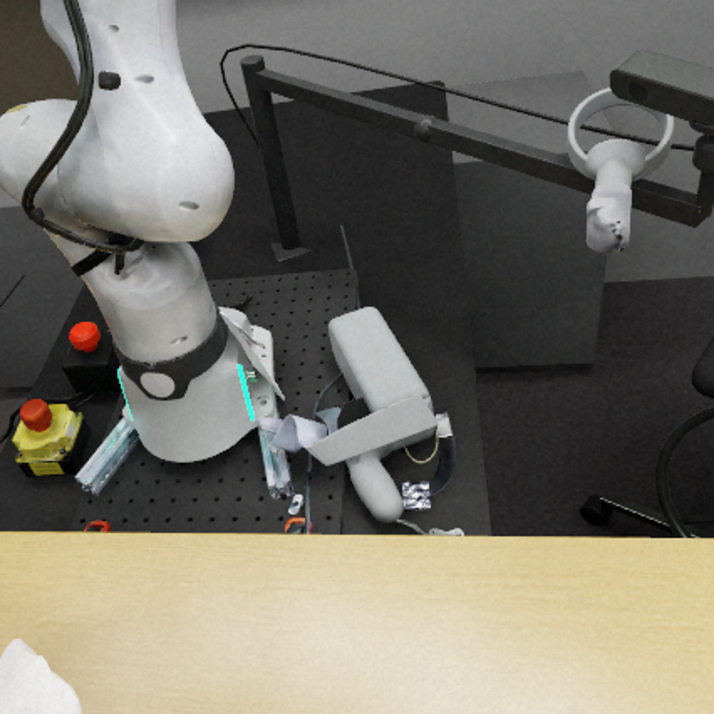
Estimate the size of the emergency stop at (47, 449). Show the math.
Actual size ≈ 8.9 cm
Edge pixels: (40, 475), (60, 404)
Size in pixels = √((60 - 40)² + (475 - 404)²) = 74 px
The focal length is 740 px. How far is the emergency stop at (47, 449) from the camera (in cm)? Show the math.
Distance = focal length · actual size / size in pixels = 740 · 8.9 / 74 = 89.0 cm
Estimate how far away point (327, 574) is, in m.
0.583
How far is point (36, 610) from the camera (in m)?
0.603
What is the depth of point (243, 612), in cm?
57.0
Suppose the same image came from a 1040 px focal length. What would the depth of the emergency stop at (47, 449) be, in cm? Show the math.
Distance = focal length · actual size / size in pixels = 1040 · 8.9 / 74 = 125.1 cm
